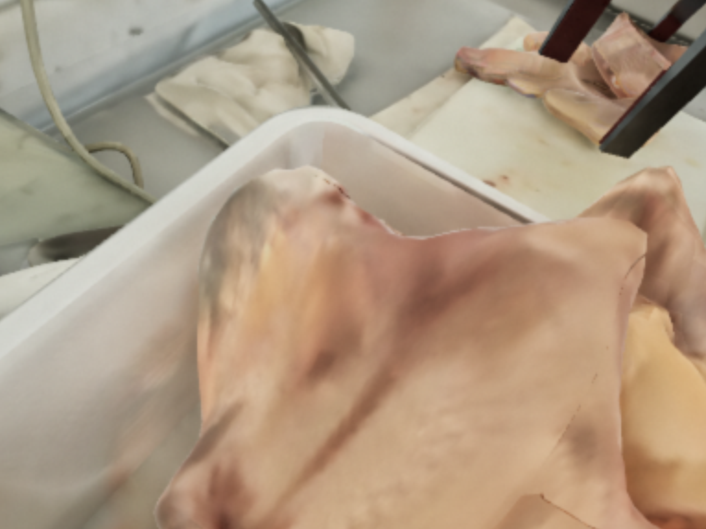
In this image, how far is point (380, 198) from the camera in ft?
0.685

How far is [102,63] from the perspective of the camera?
0.435 meters

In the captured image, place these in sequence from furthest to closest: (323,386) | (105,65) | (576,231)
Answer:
(105,65) > (323,386) > (576,231)

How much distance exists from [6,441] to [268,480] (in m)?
0.080

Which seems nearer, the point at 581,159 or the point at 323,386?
the point at 323,386

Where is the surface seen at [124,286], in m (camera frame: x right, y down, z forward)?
(-0.073, 0.010, 0.147)

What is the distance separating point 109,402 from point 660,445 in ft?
0.570

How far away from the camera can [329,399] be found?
0.115 metres

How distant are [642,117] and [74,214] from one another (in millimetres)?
320

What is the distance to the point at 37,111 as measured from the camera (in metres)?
0.403

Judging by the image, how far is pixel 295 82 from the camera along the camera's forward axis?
45.9cm

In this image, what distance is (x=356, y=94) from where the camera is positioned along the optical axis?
0.504 meters

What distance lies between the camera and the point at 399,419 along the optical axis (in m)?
0.097

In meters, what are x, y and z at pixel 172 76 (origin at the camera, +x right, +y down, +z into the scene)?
(-0.168, -0.166, 0.454)

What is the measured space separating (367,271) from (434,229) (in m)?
0.101

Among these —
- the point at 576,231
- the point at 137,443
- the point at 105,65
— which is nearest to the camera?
the point at 576,231

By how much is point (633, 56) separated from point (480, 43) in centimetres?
18.8

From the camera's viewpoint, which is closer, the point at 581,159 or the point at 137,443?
the point at 137,443

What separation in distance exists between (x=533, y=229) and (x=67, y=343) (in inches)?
5.32

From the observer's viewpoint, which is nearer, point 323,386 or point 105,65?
point 323,386

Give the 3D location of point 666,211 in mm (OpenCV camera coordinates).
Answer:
(90, -13, 128)

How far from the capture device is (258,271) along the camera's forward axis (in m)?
0.124

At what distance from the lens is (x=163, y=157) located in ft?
1.341
